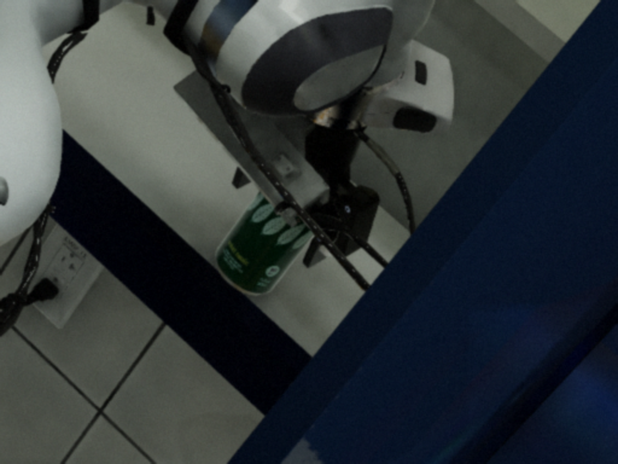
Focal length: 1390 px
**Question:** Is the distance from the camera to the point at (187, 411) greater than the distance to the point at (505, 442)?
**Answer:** Yep

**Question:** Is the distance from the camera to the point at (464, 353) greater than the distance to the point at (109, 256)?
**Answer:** Nope

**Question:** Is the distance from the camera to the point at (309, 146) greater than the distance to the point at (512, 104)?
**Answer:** Nope

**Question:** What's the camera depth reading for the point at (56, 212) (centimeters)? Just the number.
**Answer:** 121.0

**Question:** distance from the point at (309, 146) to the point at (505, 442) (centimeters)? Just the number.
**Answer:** 27.2

